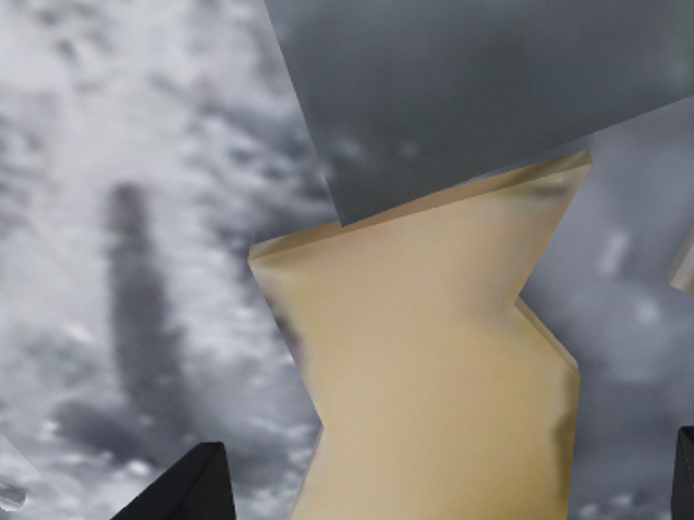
Query: From this vantage point, how far off is pixel (434, 325) (mm)?
Result: 117
Query: How far is pixel (284, 257) from where the picture was taken (mm)?
Result: 112
Query: How much distance lies between pixel (434, 325) and pixel (344, 154), point to point (mm)?
Result: 26
Query: What's the distance between pixel (537, 121) and pixel (284, 257) (mm)?
Result: 33
Query: How far is pixel (425, 362) away from pixel (515, 73) (mm)?
Result: 41
